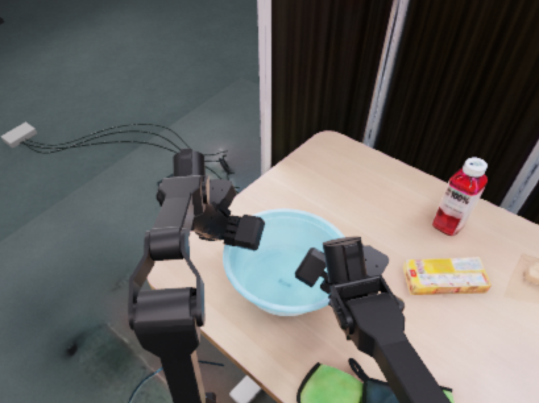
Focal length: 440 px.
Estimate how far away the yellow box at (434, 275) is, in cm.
85.8
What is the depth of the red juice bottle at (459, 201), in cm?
88.0
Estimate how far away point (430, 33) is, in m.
1.258
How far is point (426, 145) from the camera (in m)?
1.489
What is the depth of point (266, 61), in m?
1.111
